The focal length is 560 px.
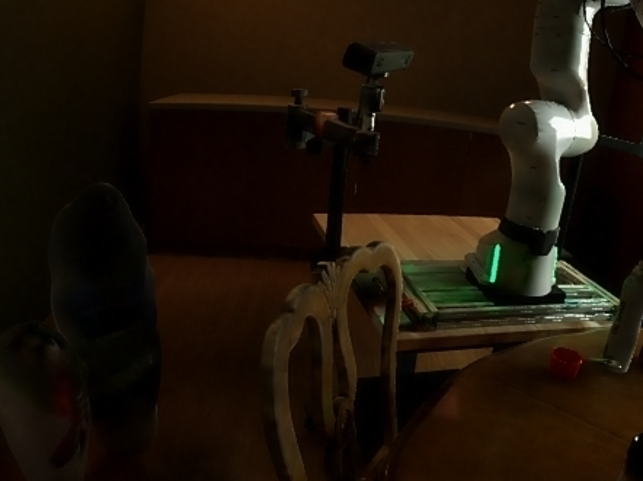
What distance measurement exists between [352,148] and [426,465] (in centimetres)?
39.9

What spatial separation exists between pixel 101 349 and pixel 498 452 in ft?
3.304

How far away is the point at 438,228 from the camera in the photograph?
160.1 centimetres

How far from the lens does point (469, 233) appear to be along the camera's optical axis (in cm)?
159.0

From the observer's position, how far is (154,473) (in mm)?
1598

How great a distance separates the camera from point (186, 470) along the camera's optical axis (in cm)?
162.0

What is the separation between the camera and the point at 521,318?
1.056 meters

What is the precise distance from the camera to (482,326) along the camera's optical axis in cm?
104.1

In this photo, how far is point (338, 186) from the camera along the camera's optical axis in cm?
127.7

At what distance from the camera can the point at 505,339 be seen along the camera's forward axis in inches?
40.90

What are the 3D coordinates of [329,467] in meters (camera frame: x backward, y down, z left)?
(-0.775, 0.332, -0.005)

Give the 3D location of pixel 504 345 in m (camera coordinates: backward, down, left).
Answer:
(-1.076, 0.211, -0.371)

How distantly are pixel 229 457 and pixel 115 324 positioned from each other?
69.2 centimetres

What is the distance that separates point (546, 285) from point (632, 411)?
37.6 centimetres

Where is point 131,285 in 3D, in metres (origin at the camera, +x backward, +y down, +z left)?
(-1.178, 0.085, 0.418)

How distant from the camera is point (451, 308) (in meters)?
1.026

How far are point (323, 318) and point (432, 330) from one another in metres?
0.356
